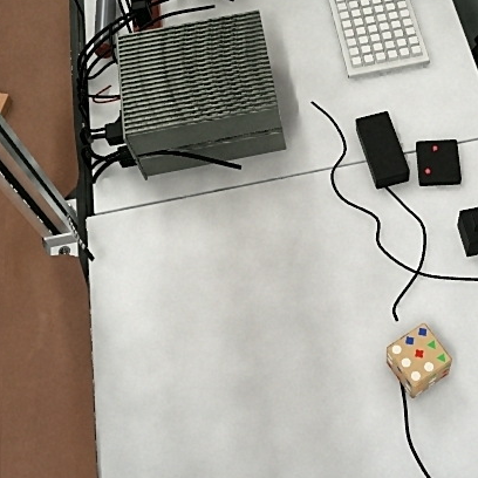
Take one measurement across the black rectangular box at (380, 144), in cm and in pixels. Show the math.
True size ≈ 11.2 cm
Endpoints: (370, 115), (394, 185)
Size in the image = sqrt((394 - 370)^2 + (185 - 115)^2) = 74 px
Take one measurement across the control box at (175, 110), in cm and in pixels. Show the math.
True size ≈ 20.5 cm
Endpoints: (160, 28), (187, 168)
Size in the image = sqrt((187 - 160)^2 + (168 - 28)^2) = 143 px
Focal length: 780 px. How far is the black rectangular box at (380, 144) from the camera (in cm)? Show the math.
Distance from the camera = focal length * true size / size in the image = 780 * 11.2 / 74 = 118.1 cm
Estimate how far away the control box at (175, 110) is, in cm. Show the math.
Distance from the camera = focal length * true size / size in the image = 780 * 20.5 / 143 = 111.8 cm
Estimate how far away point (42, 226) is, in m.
1.033
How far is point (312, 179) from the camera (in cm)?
112.5
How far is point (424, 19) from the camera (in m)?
1.266
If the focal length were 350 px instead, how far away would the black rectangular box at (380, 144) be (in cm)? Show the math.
Distance from the camera = focal length * true size / size in the image = 350 * 11.2 / 74 = 53.0 cm
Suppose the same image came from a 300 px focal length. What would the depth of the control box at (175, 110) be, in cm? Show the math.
Distance from the camera = focal length * true size / size in the image = 300 * 20.5 / 143 = 43.0 cm
